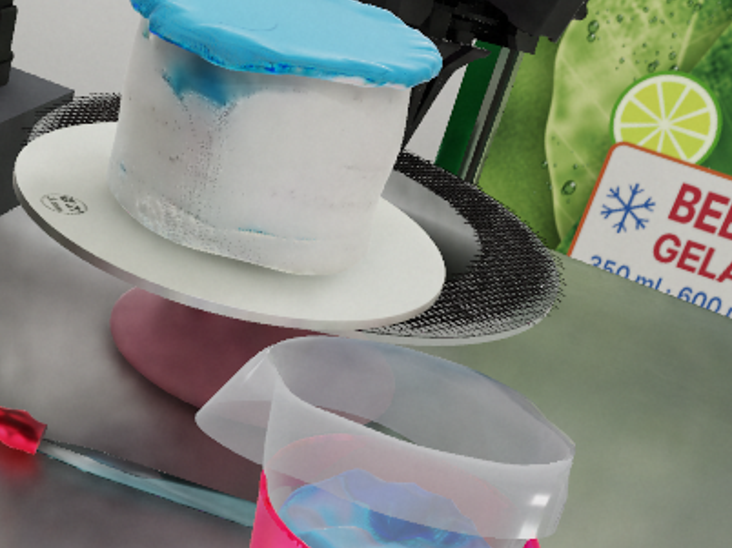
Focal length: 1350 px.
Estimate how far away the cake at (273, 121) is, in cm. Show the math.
Real size ≈ 12.7 cm
Edge pixels: (123, 77), (396, 158)
Apparent size = √((396 - 123)² + (158 - 77)²) = 285 px
Depth = focal length · real size / apparent size = 1350 · 12.7 / 285 = 60.2 cm
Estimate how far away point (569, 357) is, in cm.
86.5
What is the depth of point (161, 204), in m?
0.598
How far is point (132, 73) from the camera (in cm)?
60.3
